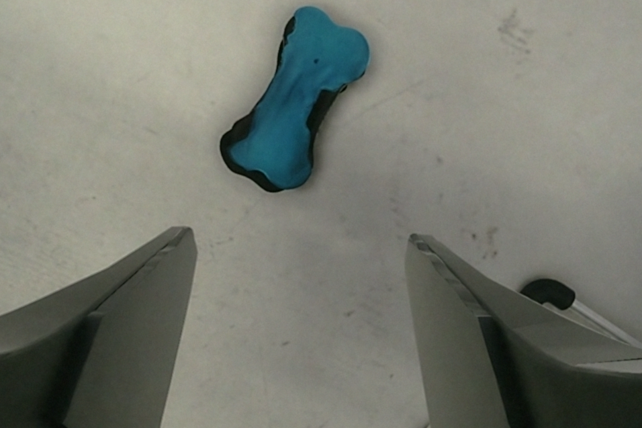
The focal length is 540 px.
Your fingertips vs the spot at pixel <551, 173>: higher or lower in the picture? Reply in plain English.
The fingertips are lower in the picture.
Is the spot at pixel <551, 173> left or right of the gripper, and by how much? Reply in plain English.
For the spot at pixel <551, 173>: 115 mm to the right.
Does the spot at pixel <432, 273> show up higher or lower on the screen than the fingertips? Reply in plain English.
In the image, the spot at pixel <432, 273> appears lower than the fingertips.
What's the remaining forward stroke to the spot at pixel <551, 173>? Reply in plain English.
The spot at pixel <551, 173>: 82 mm.
